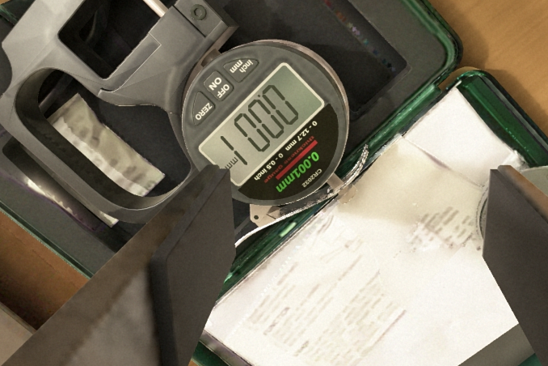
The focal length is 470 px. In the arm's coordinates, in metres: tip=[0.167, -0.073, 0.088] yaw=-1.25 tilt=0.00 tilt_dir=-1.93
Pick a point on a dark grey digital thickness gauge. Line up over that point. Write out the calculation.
Dark grey digital thickness gauge: pixel (294, 125)
Where the gripper would land: (355, 175)
Gap right in the image ~ -0.020 m
Gap up in the image ~ 0.021 m
Image right, in the arm's axes = (cos(yaw), sin(yaw)) = (cos(-1.25), sin(-1.25)) = (0.315, -0.949)
Image up, in the arm's axes = (-sin(yaw), cos(yaw)) = (0.949, 0.315)
Move = gap right * image right + gap up * image up = -0.020 * (0.315, -0.949) + 0.021 * (0.949, 0.315) = (0.014, 0.026) m
New position = tip + move = (0.167, -0.073) + (0.014, 0.026) = (0.181, -0.047) m
Length of the move = sqrt(0.014**2 + 0.026**2) = 0.030 m
Lined up already (within 0.02 m)? 0.030 >= 0.02, so no
